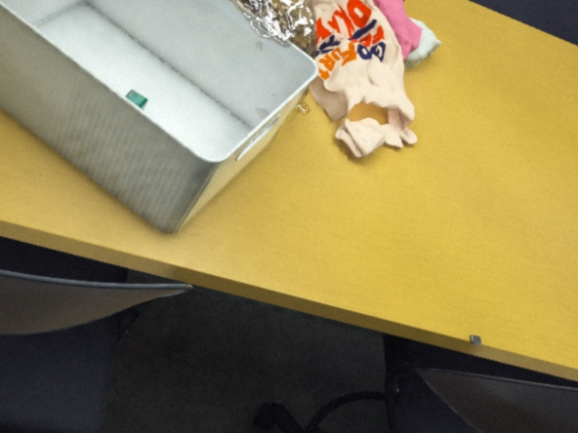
between the white basket seen at (206, 54) and the spot at (234, 349) which is further from camera
The spot at (234, 349).

How far does the camera sit from the peach cloth seen at (352, 53)? Roughly is fine.
Approximately 1.4 m.

Which of the spot at (372, 187) and the spot at (159, 423) is at the front, depth-wise?
The spot at (372, 187).

Estimate the camera's range to the spot at (492, 231). Roughly is fine.
Approximately 1.3 m.

Estimate depth: the spot at (138, 330). Roughly is fine.
Approximately 2.2 m.

